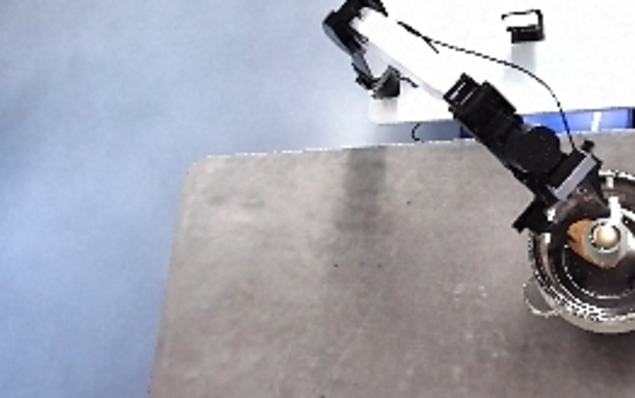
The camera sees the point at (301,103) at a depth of 7.8 ft.
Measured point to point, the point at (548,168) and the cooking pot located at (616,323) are 1.0 ft apart.
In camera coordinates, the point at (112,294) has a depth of 8.0 ft.
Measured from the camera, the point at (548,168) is 2.6 ft away.
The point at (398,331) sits 4.0 ft from the camera.
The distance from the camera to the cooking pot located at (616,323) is 3.1 ft.
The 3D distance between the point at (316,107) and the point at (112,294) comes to 3.1 ft.
